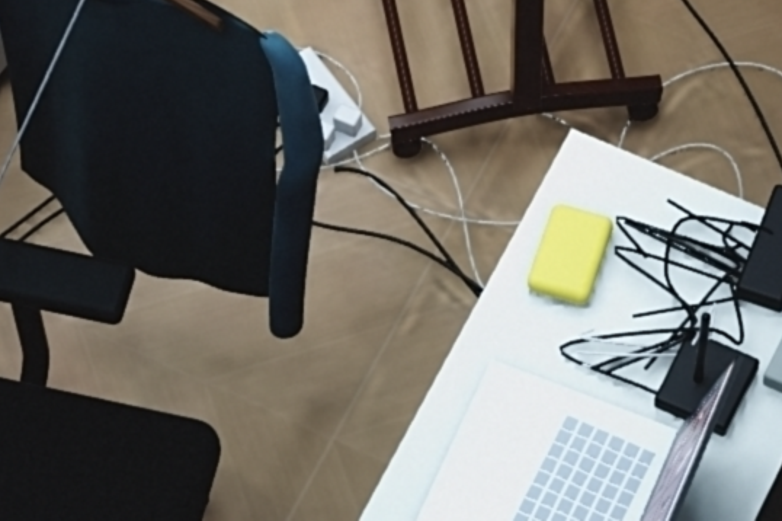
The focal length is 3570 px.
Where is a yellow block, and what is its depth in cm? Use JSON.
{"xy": [582, 258], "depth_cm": 414.1}
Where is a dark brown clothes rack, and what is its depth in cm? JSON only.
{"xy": [537, 72], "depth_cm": 496.3}
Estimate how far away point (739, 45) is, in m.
5.20
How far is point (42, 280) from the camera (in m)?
4.28
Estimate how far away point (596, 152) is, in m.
4.25
